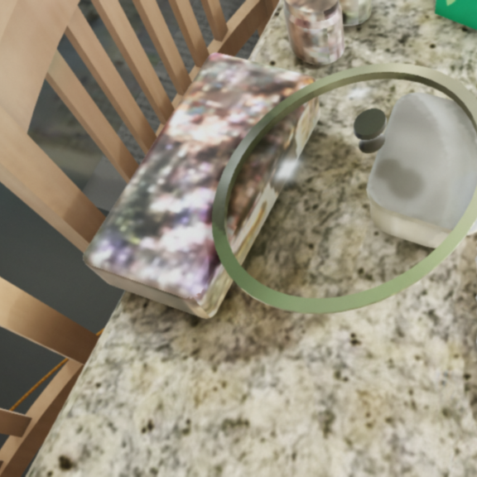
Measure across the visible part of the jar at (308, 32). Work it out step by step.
Actual span ≈ 4.8 cm
Endpoints: (287, 32), (343, 32)
Apparent span = 343 - 287 = 56 px
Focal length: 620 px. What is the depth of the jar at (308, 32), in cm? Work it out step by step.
Depth = focal length * actual span / apparent span = 620 * 4.8 / 56 = 53.1 cm
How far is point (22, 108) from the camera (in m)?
0.509
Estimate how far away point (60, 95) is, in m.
0.583
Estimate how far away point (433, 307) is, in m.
0.448
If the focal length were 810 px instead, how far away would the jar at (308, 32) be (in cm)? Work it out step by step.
Depth = focal length * actual span / apparent span = 810 * 4.8 / 56 = 69.4 cm
